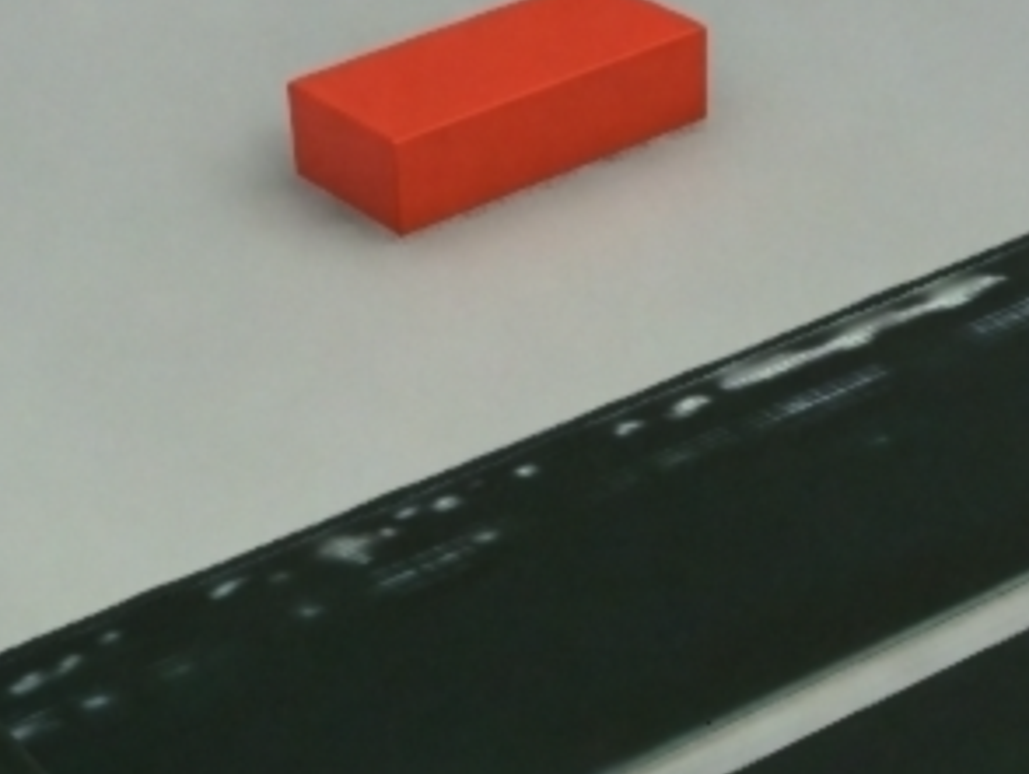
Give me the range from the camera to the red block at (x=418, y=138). It's roughly 32.4 cm from the lens.
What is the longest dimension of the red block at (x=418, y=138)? I'd put the red block at (x=418, y=138) at 5.6 cm.
